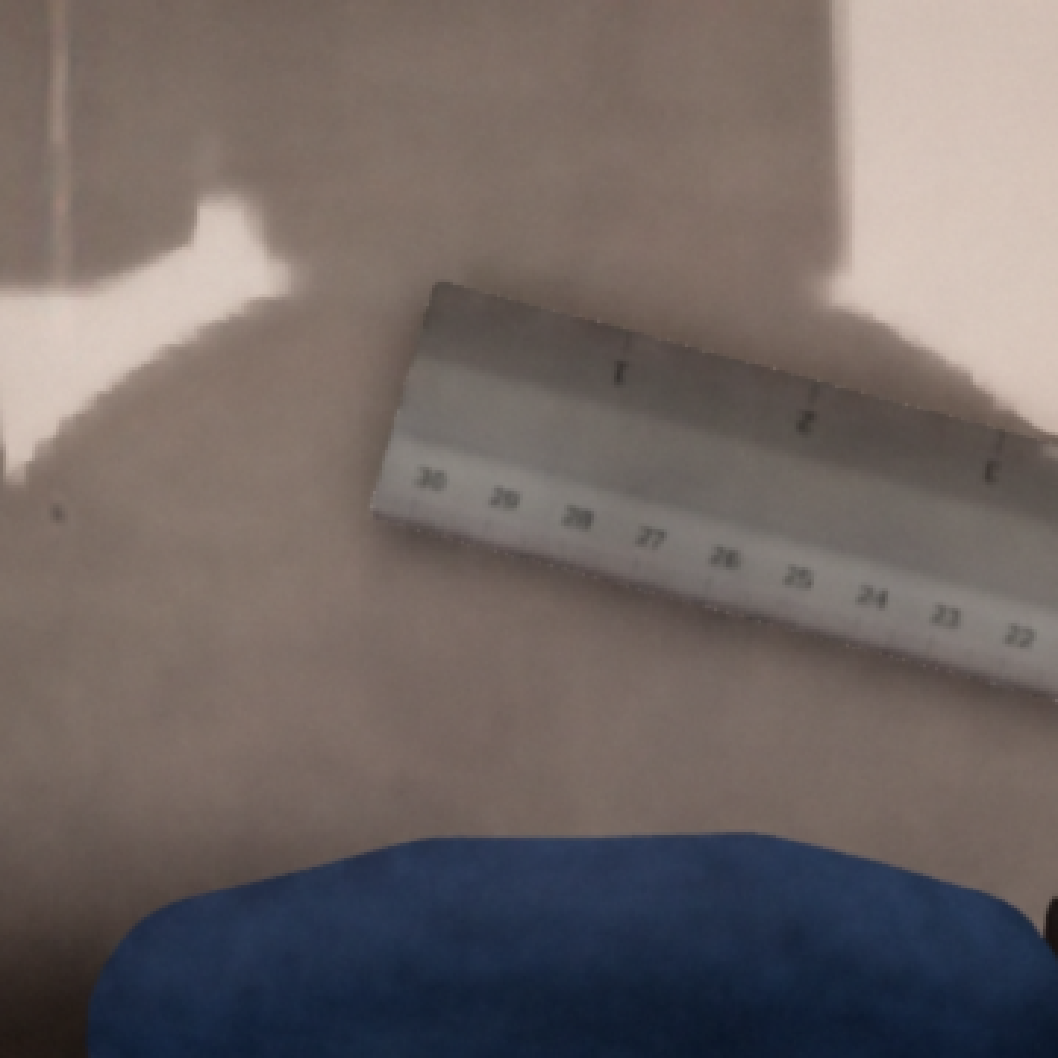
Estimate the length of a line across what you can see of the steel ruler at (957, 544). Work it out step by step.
Physical size ≈ 3.3 cm
Opposite edges: (925, 667), (989, 426)
Apparent size = √((989 - 925)² + (667 - 426)²) = 249 px
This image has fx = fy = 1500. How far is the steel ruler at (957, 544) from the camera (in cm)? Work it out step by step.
Distance from the camera = focal length · physical size / apparent size = 1500 · 3.3 / 249 = 19.9 cm
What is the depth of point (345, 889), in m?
0.064
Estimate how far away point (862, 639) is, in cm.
19.6
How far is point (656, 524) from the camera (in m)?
0.197
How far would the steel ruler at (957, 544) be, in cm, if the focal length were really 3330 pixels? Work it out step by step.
Distance from the camera = focal length · physical size / apparent size = 3330 · 3.3 / 249 = 44.1 cm
